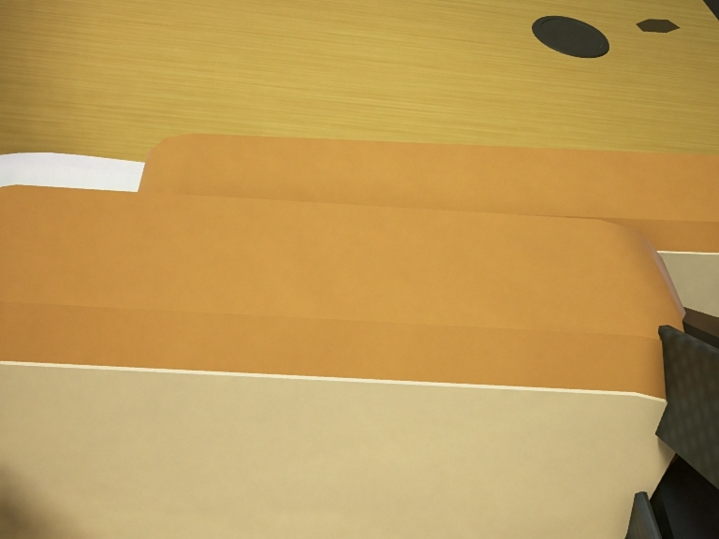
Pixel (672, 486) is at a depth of 2.7 inches.
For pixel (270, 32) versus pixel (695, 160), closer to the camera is pixel (695, 160).
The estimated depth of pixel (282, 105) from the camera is 18.6 inches.
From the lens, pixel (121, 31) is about 19.7 inches away.
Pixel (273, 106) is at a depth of 18.6 inches.
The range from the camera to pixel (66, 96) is 17.5 inches.
